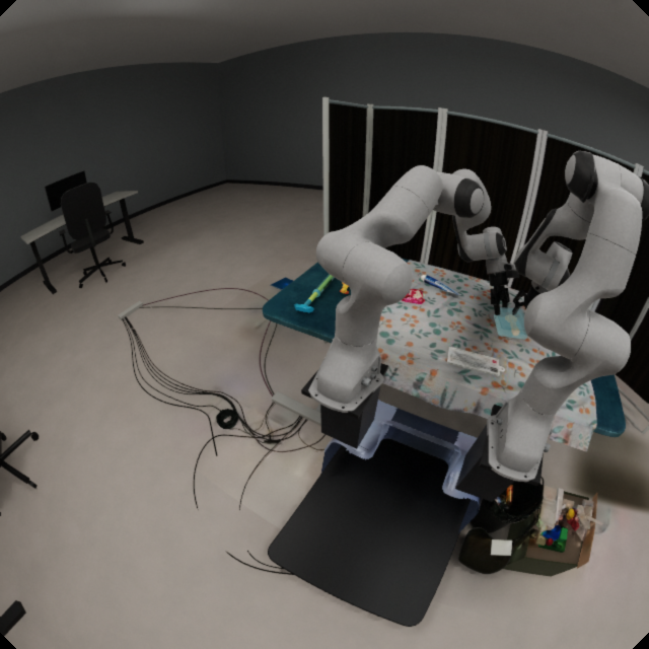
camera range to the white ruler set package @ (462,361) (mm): 893
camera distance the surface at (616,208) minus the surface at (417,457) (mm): -879
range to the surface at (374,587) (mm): 785
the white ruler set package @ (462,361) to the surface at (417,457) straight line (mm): 565
